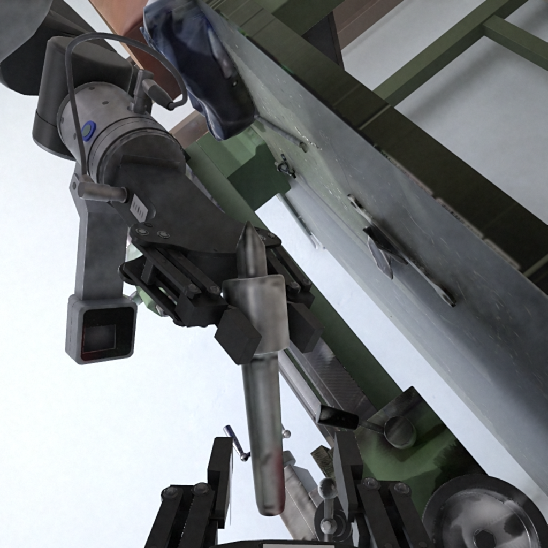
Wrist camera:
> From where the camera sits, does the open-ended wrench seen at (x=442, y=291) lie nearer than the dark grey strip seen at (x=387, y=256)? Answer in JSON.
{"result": true}
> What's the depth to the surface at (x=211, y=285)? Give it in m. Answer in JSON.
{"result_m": 0.223}
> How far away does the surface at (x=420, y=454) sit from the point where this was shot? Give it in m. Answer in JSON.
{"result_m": 0.450}
